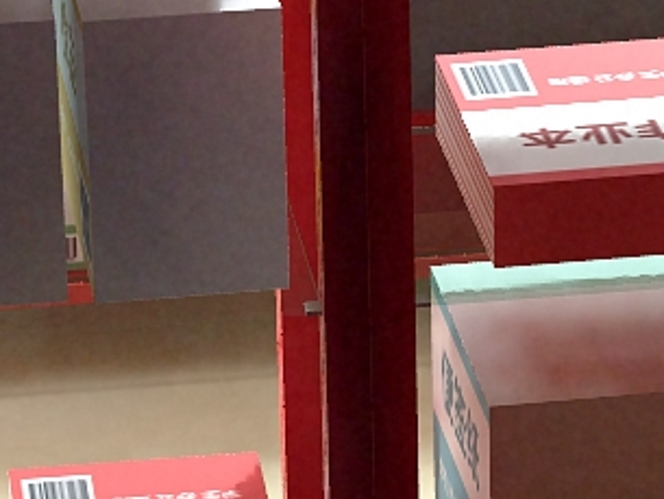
Along the camera's viewing axis, pixel (458, 42) is four hundred ninety-one centimetres out.
Comparing pixel (81, 428) and pixel (116, 166), the smaller distance from the camera belongs to pixel (116, 166).
The distance separating pixel (116, 166) and pixel (142, 238) is roughly five centimetres.
The scene depth at pixel (499, 16) is four hundred ninety-one centimetres.
